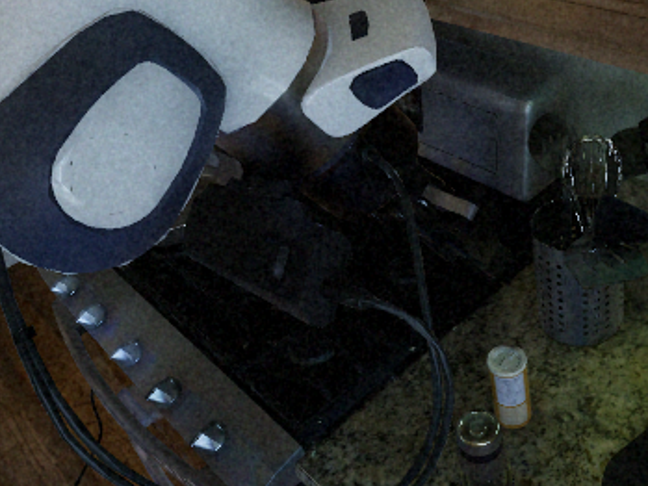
[request] What is the distance between pixel (424, 449) and the utensil holder at (554, 268), measured point to point in m?
[reply] Around 0.607 m
[request] Compute the depth of pixel (143, 286) in camera coordinates. [m]
[reply] Around 1.300 m
[request] Pixel (348, 468) to pixel (220, 396), how far in m?
[reply] Around 0.231 m
